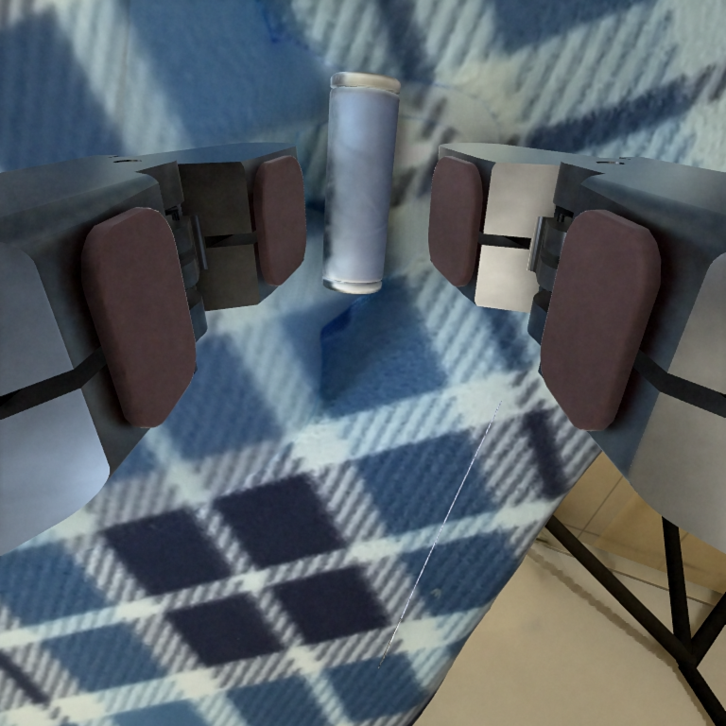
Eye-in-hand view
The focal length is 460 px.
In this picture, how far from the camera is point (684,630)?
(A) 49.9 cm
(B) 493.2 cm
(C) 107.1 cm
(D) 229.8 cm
(C)
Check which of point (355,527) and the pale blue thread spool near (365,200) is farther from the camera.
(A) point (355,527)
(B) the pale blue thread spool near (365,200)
(A)
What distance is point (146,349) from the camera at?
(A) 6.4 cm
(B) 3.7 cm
(A)
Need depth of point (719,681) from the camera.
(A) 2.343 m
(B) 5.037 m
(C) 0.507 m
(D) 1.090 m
(D)
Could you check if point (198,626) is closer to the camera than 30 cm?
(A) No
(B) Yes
(B)
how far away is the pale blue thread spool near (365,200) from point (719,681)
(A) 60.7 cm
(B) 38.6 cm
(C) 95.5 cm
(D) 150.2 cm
(D)
